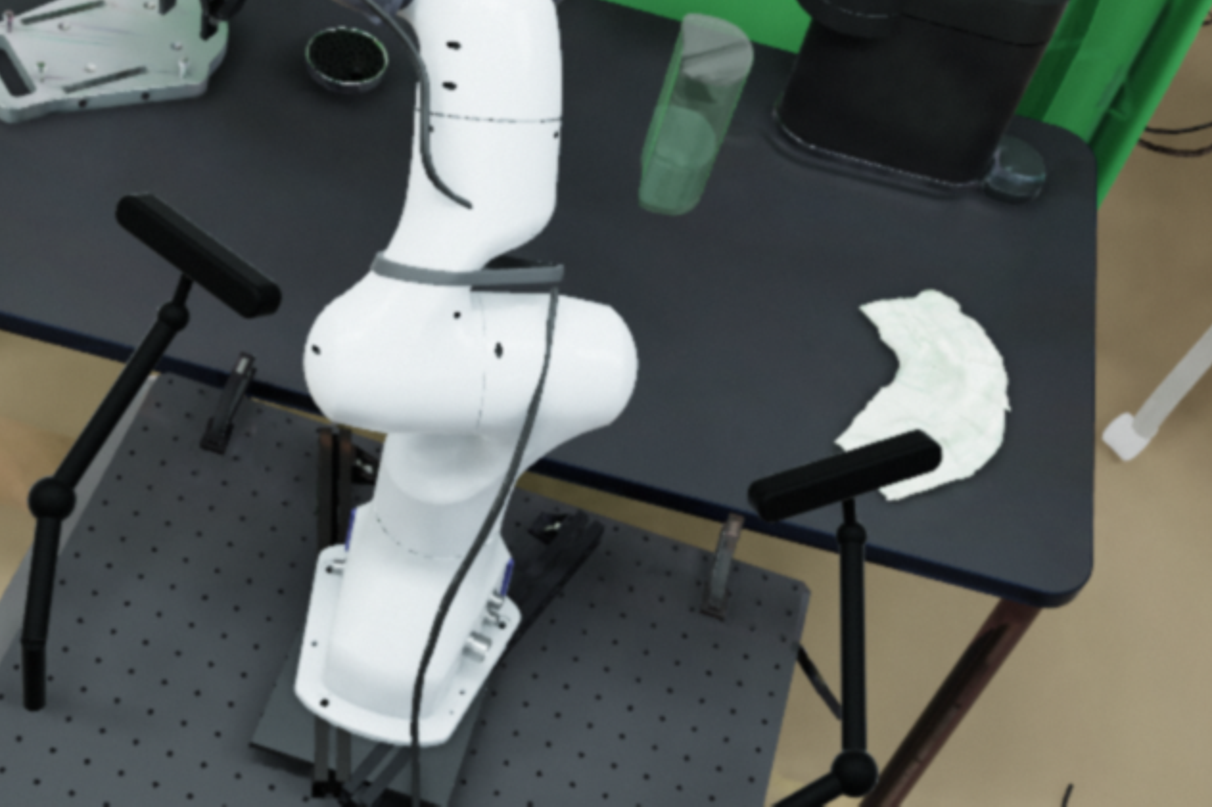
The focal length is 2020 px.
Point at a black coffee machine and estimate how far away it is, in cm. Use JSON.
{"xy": [932, 106], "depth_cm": 226.2}
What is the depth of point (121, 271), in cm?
202.0
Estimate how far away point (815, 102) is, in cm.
229.4
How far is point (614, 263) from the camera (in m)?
2.166
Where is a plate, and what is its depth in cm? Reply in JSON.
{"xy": [139, 60], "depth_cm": 218.6}
